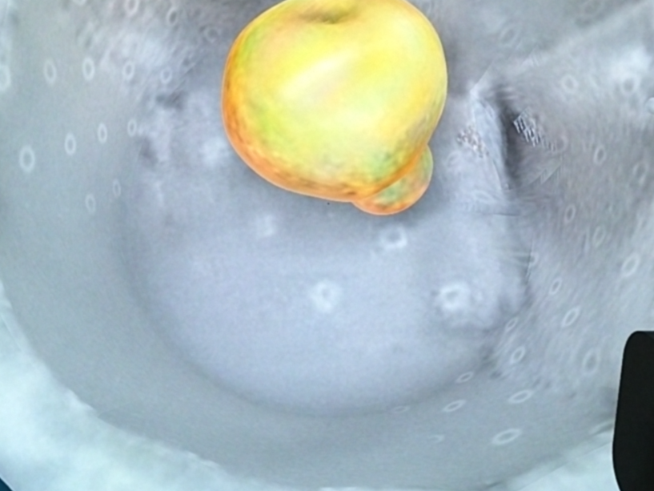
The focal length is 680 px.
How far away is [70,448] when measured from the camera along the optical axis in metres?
0.135

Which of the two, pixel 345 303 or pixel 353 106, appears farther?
pixel 345 303

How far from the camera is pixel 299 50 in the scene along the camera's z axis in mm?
196

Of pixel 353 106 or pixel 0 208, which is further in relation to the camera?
pixel 353 106

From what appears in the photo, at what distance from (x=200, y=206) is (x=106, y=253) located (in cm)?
4.3

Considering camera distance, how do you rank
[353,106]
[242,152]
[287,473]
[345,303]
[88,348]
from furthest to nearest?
[345,303] → [242,152] → [353,106] → [88,348] → [287,473]

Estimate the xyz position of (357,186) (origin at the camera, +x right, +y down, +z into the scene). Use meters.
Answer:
(0.010, -0.019, 0.215)

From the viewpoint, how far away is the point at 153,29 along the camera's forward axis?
0.230 metres

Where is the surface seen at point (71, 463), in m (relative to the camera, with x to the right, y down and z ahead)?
(-0.050, 0.043, 0.134)

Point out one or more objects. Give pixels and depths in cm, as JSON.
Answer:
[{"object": "yellow pear", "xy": [360, 140], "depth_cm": 20.1}]

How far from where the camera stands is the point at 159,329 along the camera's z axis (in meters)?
0.237

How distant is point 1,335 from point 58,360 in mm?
14

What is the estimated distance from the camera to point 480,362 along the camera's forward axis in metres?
0.233

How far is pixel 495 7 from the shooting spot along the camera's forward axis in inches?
8.45

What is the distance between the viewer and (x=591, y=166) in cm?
21.1

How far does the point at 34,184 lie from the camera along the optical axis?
0.182 m

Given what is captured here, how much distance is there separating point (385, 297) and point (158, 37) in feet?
0.404
